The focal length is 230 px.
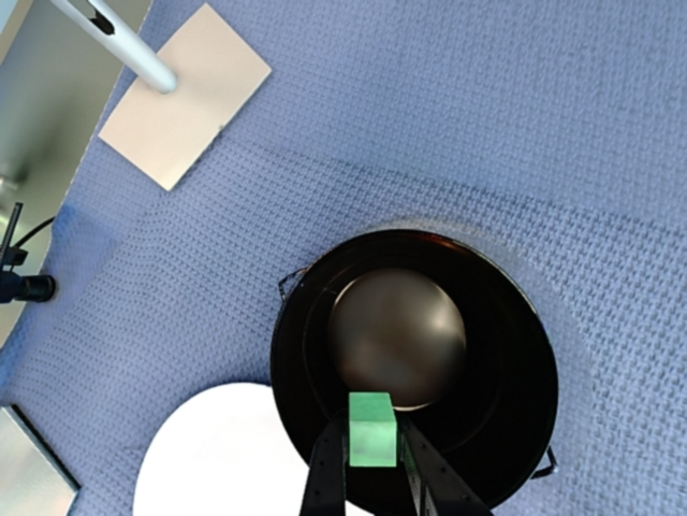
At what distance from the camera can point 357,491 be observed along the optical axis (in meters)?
0.140

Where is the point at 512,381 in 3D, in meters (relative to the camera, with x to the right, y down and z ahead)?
(0.112, 0.081, 0.152)

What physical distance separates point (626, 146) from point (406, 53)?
232 millimetres

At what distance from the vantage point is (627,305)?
0.193 metres

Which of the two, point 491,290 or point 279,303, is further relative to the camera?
point 279,303

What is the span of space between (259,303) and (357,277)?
4.50 inches

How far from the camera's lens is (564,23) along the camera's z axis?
23.1cm

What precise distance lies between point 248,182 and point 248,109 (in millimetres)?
98

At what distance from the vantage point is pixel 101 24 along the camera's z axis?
9.89 inches

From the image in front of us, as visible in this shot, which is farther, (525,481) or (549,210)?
(549,210)

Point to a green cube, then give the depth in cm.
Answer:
(376,426), 9.8 cm

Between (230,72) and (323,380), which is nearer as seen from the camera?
(323,380)

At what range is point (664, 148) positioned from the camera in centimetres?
20.2

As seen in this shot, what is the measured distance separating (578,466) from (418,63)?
40.4 cm

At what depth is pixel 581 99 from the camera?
21.9 cm

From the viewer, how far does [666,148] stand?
0.201 meters

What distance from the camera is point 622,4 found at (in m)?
0.223

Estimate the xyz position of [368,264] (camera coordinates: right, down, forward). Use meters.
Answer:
(0.023, 0.006, 0.211)
